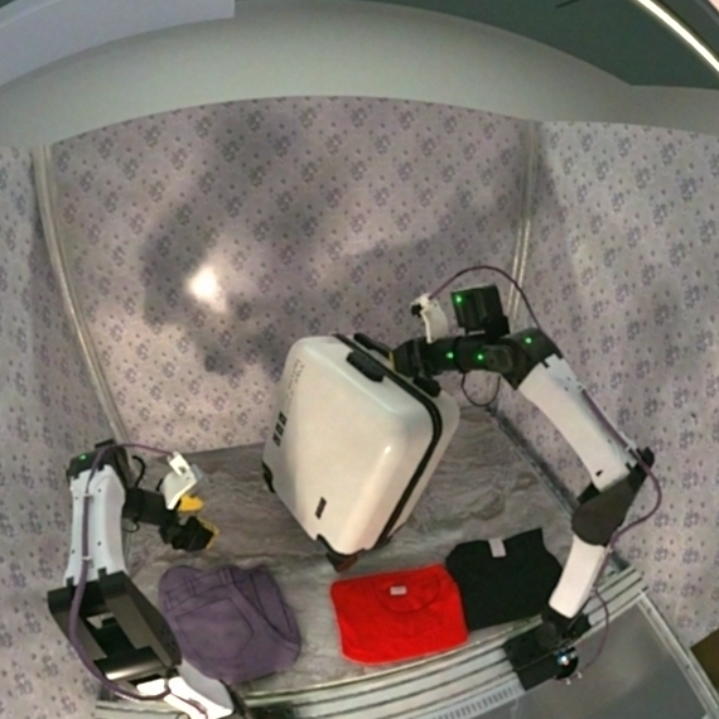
Depth estimate for the black folded shirt located at (492, 578), please. Answer in cm. Answer: around 66.1 cm
Depth estimate for the white luggage located at (371, 453), please. Answer in cm. Answer: around 53.7 cm
Depth estimate for the red folded shirt located at (400, 619), please. Answer in cm. Answer: around 59.6 cm
Depth estimate for the surface at (385, 372), please. Answer in cm. Answer: around 62.7 cm
Depth estimate for the surface at (109, 247), please. Answer in cm. Answer: around 70.7 cm
Depth estimate for the surface at (276, 178), please. Answer in cm. Answer: around 75.2 cm
Pick the farther one: the surface at (491, 324) or the surface at (469, 491). Answer: the surface at (469, 491)
i need the depth for the surface at (175, 593)
Answer in cm. Answer: around 60.5 cm
